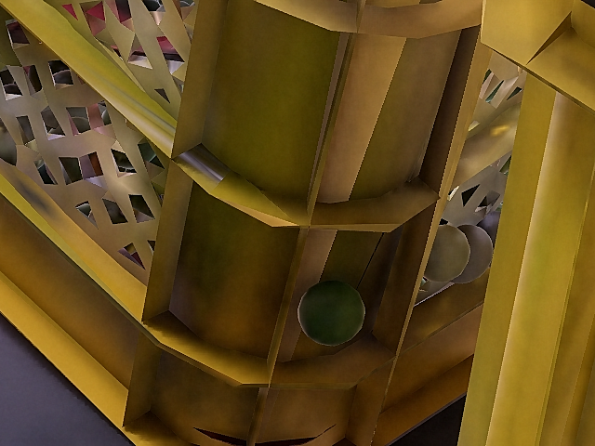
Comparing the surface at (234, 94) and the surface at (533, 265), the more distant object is the surface at (234, 94).
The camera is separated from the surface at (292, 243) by 692 mm.
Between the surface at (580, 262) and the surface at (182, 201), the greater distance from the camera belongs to the surface at (182, 201).
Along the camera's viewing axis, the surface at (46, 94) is 737 mm out.
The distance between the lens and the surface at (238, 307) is 716 mm.
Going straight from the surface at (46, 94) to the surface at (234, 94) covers 94 mm.
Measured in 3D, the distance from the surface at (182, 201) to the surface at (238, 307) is 38 mm.
